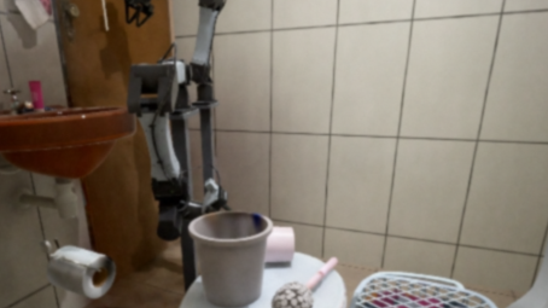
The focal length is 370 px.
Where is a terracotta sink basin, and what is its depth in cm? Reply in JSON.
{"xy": [46, 134], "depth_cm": 90.0}
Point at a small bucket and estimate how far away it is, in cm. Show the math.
Location: (223, 271)
Edge pixels: (198, 259), (265, 259)
Apparent span = 265 − 198 = 67 px
Real span ≈ 14.6 cm
Distance = focal length × real span ÷ apparent span = 370 × 14.6 ÷ 67 = 80.6 cm
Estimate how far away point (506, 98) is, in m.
1.45
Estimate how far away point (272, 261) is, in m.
1.01
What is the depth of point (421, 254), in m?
1.76
